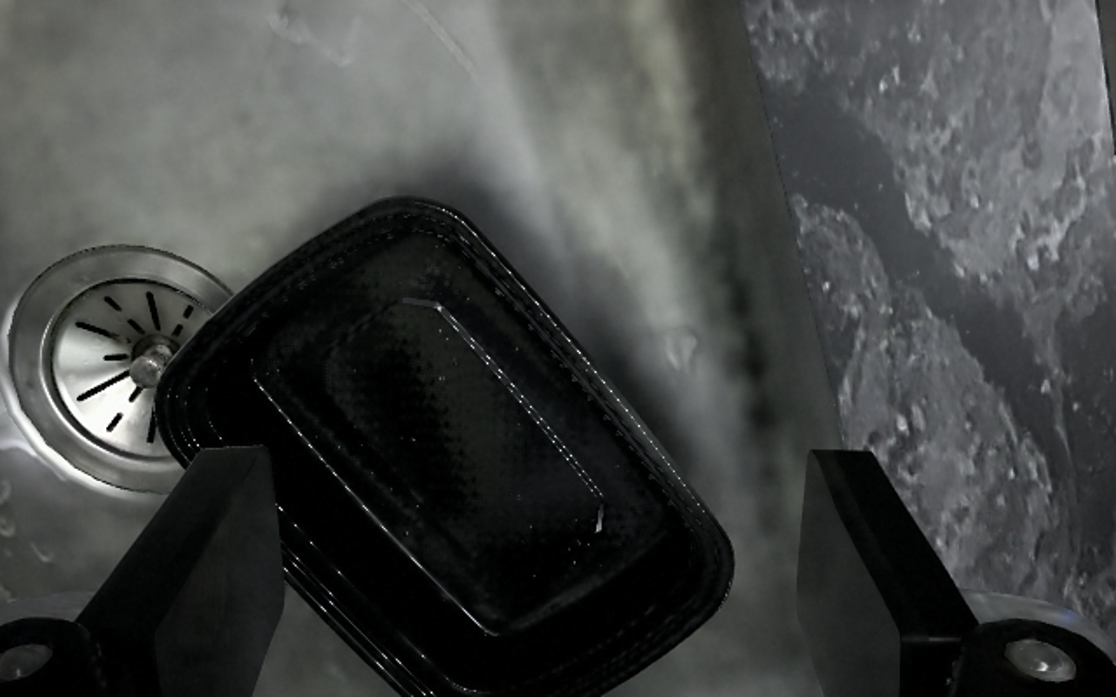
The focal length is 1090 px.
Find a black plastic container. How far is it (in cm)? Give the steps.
Position in the image: (363, 373)
Endpoints: (263, 272), (626, 681)
Size in pixels = √((626 − 263)² + (681 − 272)²) = 547 px
Physical size ≈ 22.4 cm
Distance = focal length × physical size ÷ size in pixels = 1090 × 22.4 ÷ 547 = 44.6 cm
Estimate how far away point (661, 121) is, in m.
0.422
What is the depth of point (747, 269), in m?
0.430
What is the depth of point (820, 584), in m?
0.114
